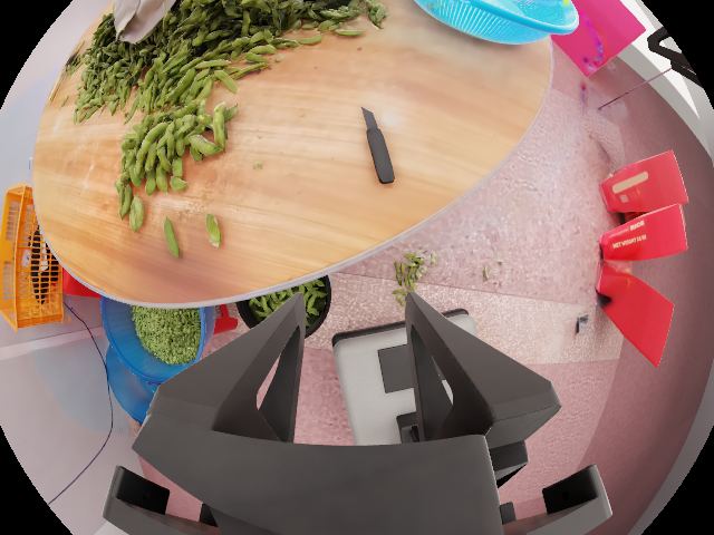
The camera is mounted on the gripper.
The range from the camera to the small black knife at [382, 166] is 236mm.
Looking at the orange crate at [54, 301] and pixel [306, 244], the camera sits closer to pixel [306, 244].
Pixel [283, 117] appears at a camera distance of 245mm.
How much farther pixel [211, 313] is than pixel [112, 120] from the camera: 458mm.
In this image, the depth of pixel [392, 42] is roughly 247mm.
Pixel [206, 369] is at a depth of 54mm.
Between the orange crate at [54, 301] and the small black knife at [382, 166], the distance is 1155mm.
